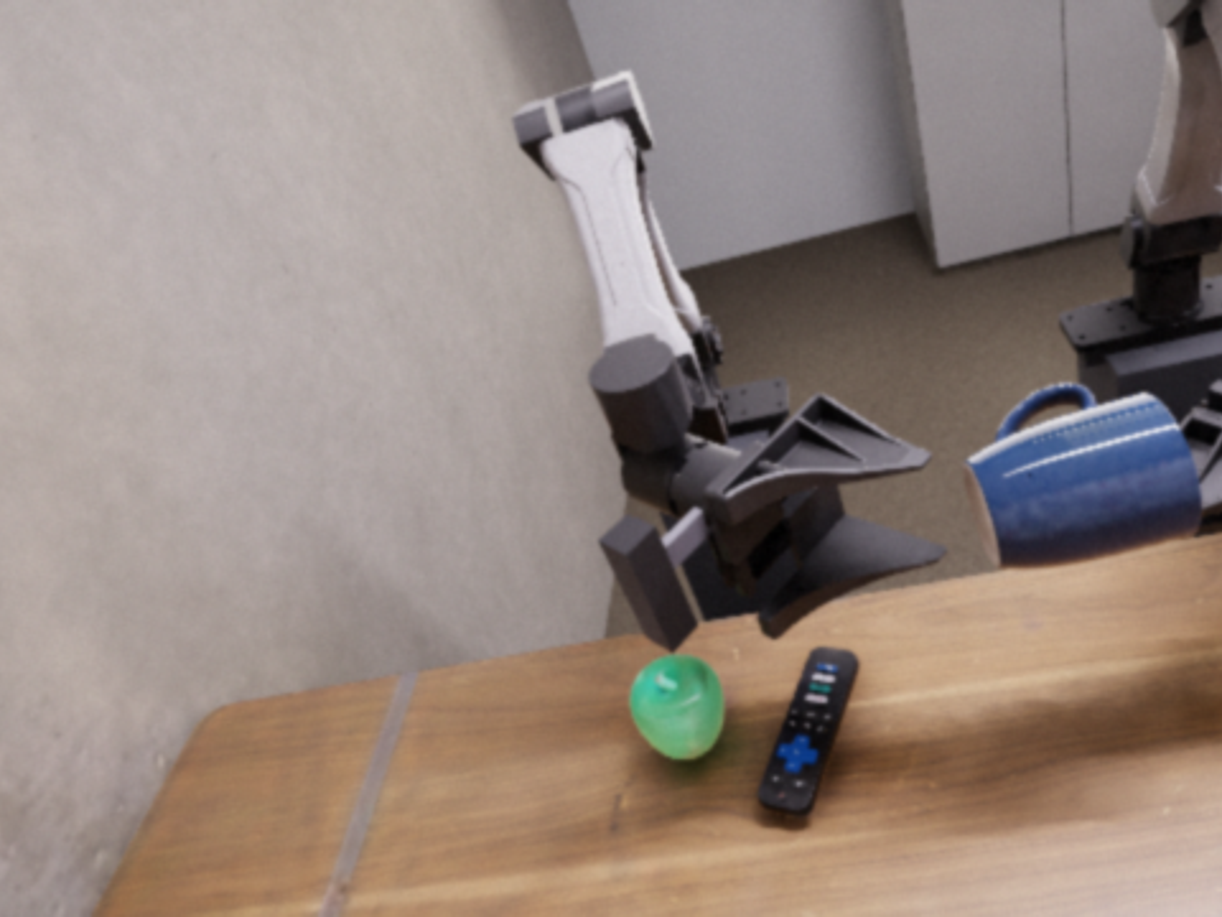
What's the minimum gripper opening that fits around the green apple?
67 millimetres

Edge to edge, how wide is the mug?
121 millimetres

